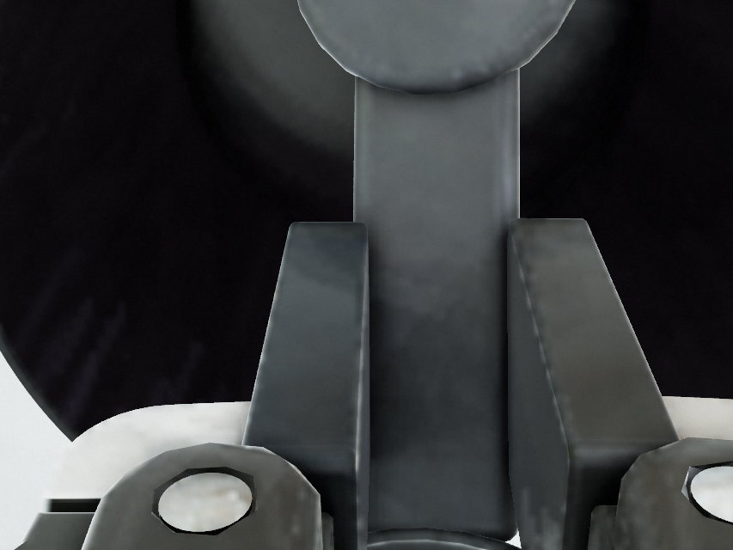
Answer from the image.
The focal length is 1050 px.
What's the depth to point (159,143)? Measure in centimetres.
Around 22.6cm.
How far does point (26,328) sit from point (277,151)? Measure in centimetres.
Around 10.1cm.
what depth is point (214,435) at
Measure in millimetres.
Around 68mm.
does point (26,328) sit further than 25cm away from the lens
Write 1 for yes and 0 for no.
0
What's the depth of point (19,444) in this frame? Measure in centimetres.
Around 30.0cm.
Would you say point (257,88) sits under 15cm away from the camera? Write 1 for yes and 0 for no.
0
